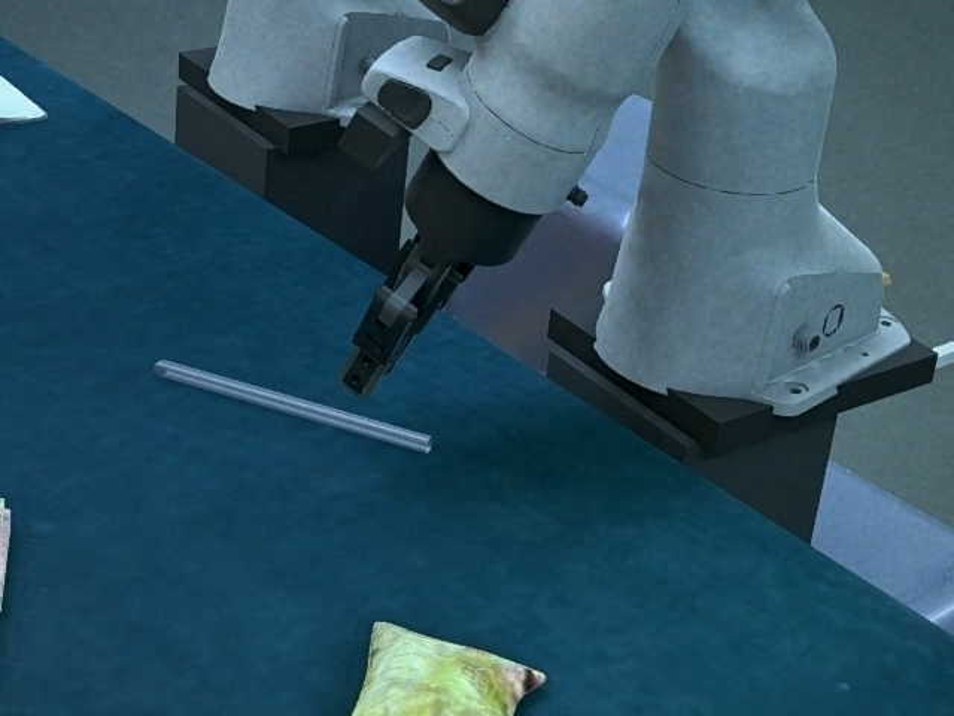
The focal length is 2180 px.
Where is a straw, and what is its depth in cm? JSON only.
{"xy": [212, 385], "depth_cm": 137.0}
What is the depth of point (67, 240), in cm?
153.9
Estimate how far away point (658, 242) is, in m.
1.382
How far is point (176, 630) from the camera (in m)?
1.156
